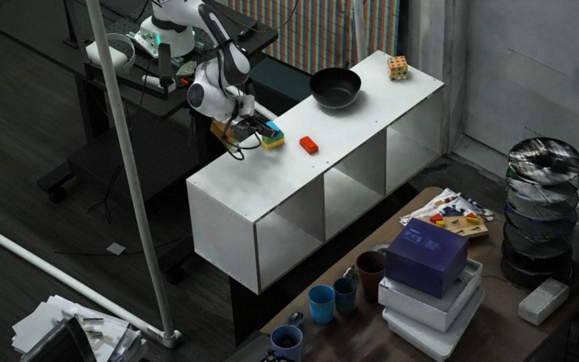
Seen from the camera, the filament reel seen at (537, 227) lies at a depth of 12 feet.
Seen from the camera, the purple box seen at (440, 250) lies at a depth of 12 feet.
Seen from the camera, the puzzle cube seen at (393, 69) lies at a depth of 14 feet.
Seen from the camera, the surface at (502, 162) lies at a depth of 17 feet.
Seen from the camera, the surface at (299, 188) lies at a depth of 13 feet.
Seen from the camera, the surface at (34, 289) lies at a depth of 16 feet.
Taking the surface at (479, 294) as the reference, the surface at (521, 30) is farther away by 4 feet.
